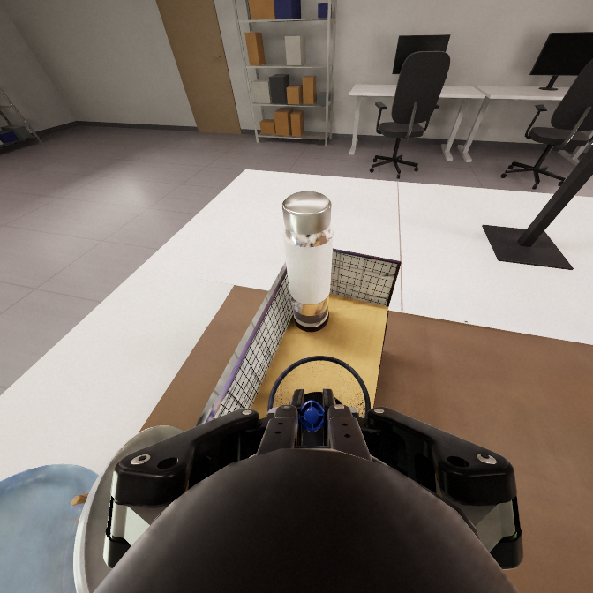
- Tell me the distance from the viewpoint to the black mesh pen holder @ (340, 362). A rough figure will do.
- 0.23 m.
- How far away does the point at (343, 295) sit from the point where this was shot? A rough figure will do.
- 0.42 m.
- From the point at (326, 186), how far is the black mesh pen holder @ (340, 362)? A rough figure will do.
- 1.01 m.
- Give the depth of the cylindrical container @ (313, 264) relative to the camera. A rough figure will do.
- 0.26 m.
